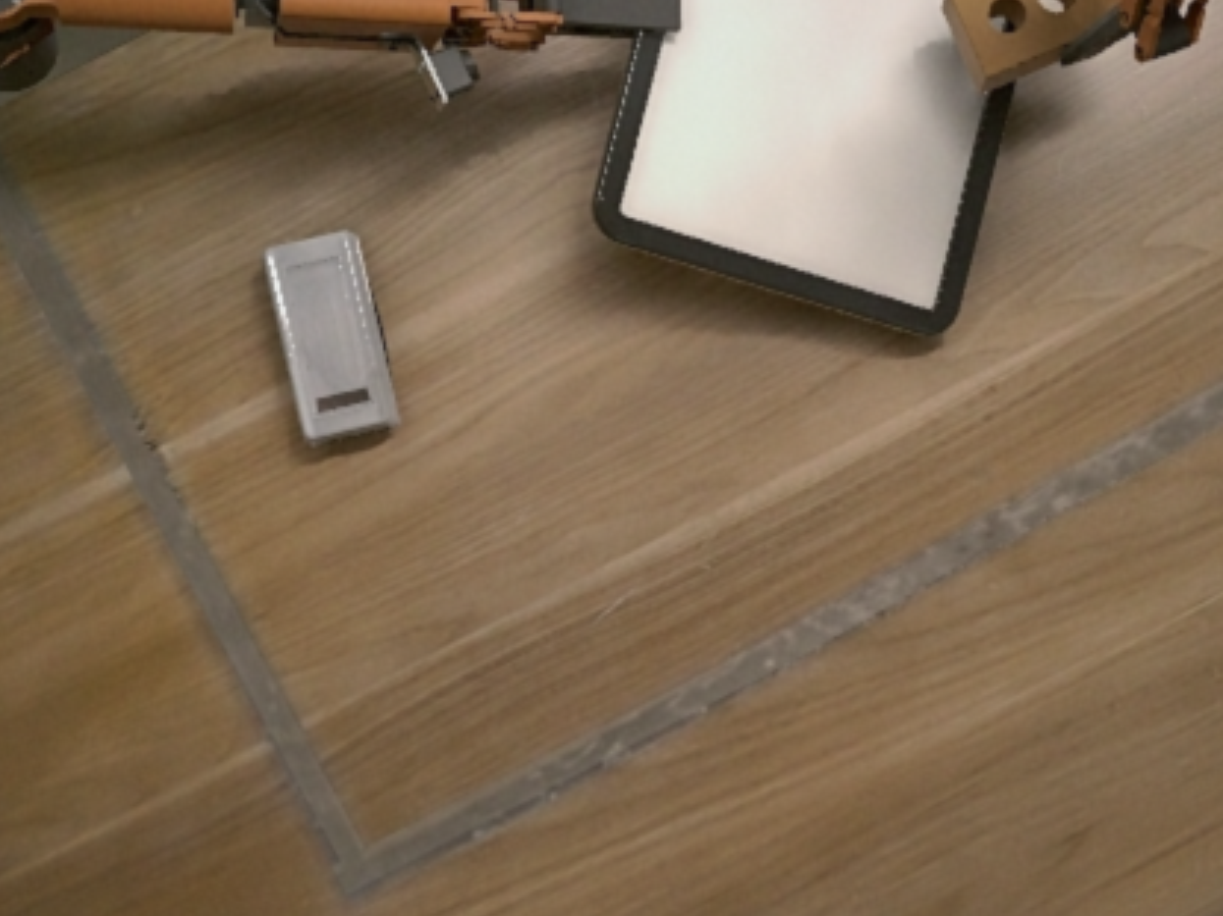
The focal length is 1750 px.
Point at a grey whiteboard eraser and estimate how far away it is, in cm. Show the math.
Pixel: (319, 375)
Opposite edges: (310, 239), (354, 435)
Size in pixels = sqrt((354 - 310)^2 + (435 - 239)^2) = 201 px
Actual size ≈ 11.1 cm
Distance from the camera = focal length * actual size / size in pixels = 1750 * 11.1 / 201 = 96.6 cm
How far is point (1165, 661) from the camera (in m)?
0.997
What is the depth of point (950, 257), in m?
0.977
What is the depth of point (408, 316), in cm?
99.4
